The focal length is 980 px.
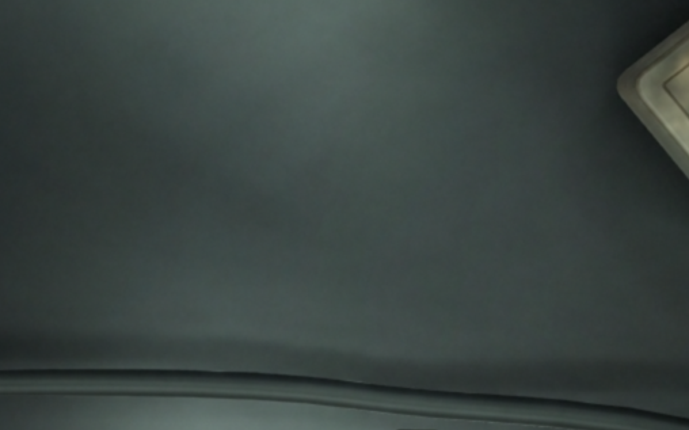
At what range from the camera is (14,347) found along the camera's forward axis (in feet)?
0.866

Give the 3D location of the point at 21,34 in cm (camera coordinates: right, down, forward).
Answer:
(-8.2, -4.6, 25.3)

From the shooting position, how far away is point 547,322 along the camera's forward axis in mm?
246

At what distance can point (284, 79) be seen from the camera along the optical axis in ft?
0.810

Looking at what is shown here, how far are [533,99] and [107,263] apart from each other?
0.386ft

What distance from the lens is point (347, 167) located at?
0.812 feet

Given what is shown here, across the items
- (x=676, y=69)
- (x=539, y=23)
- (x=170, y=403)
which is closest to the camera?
(x=676, y=69)

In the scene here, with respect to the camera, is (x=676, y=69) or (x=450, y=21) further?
(x=450, y=21)

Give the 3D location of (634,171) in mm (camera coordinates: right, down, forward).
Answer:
(71, -11, 239)

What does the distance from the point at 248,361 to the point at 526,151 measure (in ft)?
0.296

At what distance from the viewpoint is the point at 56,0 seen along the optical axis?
25.1cm

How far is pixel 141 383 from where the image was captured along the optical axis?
0.808ft

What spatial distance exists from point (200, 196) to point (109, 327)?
0.044 m

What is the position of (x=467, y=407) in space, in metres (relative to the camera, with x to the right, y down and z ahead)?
(0.030, 0.048, 0.239)

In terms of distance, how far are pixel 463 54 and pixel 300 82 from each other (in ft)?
0.134

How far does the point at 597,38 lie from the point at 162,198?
116 millimetres

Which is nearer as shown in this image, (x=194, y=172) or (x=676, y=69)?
(x=676, y=69)

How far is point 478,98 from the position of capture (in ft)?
0.793

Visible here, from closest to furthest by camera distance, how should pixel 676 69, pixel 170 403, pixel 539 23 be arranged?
pixel 676 69 → pixel 539 23 → pixel 170 403

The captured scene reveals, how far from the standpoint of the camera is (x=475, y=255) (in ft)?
0.809

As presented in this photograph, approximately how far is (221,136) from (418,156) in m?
0.050

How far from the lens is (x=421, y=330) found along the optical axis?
9.86 inches

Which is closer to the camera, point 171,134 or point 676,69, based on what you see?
point 676,69
